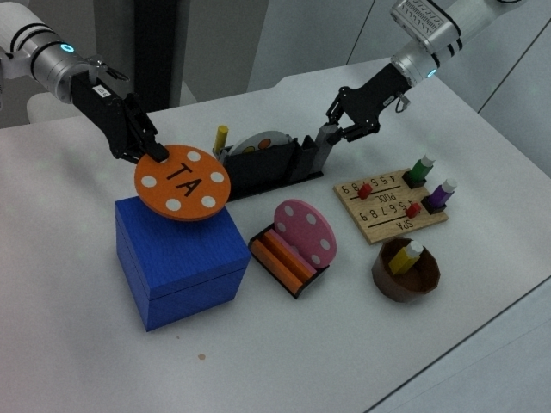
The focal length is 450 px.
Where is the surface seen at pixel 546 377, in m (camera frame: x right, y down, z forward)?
(0.059, 0.037, 0.098)

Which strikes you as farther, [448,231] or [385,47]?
[385,47]

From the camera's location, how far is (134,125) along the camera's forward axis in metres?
0.483

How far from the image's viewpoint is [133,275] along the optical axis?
0.517m

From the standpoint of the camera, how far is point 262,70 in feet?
5.418

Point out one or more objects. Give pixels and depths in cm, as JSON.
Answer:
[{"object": "pink disc", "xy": [307, 237], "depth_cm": 60.0}, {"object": "orange disc", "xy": [195, 188], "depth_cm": 48.8}, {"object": "box", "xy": [191, 267], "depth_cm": 47.4}, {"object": "black rack", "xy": [272, 164], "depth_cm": 68.8}, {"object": "white disc", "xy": [251, 144], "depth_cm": 63.4}, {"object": "board", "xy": [396, 208], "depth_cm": 75.2}]

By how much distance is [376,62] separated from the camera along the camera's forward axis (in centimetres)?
104.5

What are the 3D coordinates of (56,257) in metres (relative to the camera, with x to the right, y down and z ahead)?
(-0.274, 0.064, 0.561)

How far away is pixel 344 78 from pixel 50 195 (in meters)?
0.635

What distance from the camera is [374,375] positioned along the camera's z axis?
1.878ft

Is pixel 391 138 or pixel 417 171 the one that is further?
pixel 391 138

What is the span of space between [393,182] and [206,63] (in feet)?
5.137

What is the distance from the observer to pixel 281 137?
2.151 ft

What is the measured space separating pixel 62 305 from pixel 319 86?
641 millimetres

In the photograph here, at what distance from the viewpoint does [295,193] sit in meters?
0.730

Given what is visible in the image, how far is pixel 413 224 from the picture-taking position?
739 millimetres

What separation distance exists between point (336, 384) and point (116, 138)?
1.294ft

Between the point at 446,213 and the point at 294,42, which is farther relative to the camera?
the point at 294,42
